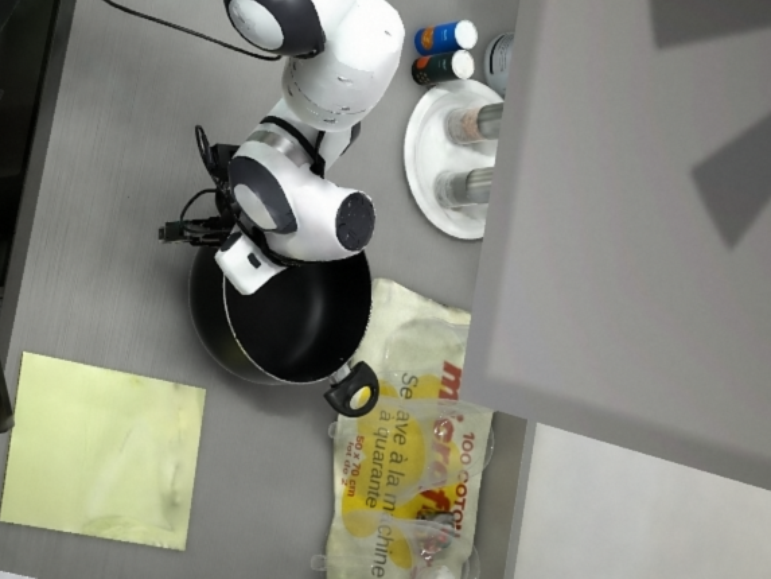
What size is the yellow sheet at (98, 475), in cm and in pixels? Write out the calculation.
Actual size ≈ 21.1 cm
Edges: (89, 535), (116, 370)
Size in the image = √((116 - 89)² + (535 - 370)²) = 167 px
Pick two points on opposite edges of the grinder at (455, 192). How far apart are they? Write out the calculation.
Actual size ≈ 4.7 cm
Edges: (452, 172), (457, 205)
Size in the image = √((457 - 452)² + (205 - 172)²) = 33 px
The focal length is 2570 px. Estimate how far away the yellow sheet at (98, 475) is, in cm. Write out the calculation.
Depth = focal length · actual size / size in the image = 2570 · 21.1 / 167 = 324.7 cm
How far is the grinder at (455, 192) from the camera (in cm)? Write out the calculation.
Depth = focal length · actual size / size in the image = 2570 · 4.7 / 33 = 366.0 cm
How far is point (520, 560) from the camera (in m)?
3.533
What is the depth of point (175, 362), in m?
3.321
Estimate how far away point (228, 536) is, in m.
3.356
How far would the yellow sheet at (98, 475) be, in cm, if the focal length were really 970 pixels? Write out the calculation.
Depth = focal length · actual size / size in the image = 970 · 21.1 / 167 = 122.6 cm
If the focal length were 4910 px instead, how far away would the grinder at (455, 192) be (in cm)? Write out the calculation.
Depth = focal length · actual size / size in the image = 4910 · 4.7 / 33 = 699.3 cm
